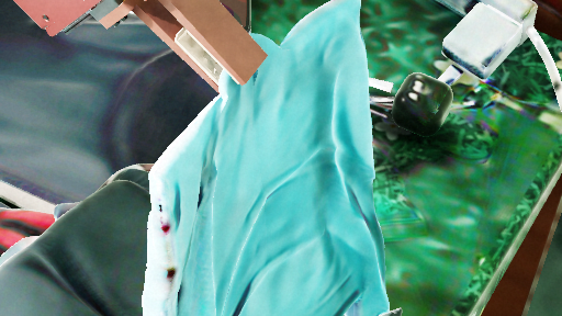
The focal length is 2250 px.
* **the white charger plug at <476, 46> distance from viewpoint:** 5.8 ft
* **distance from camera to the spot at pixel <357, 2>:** 4.0 ft
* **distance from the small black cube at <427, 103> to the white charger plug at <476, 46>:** 0.3 ft
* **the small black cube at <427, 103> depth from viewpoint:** 5.7 ft
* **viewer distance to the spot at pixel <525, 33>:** 6.0 ft
